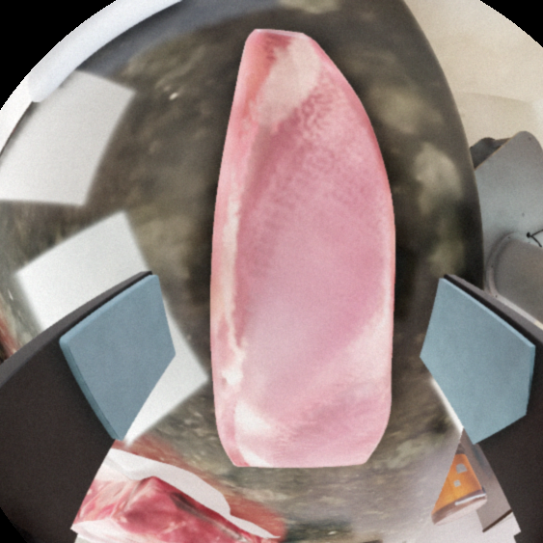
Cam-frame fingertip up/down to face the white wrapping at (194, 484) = down
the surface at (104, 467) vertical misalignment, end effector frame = 6.4 inches down
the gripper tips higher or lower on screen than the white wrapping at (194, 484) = higher
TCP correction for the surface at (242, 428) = 1.0 inches left, then 2.3 inches down
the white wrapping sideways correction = 3.1 inches left
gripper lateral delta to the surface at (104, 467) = 7.1 inches left
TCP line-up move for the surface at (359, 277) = 0.7 inches right, then 0.4 inches up
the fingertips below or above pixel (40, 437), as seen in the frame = above
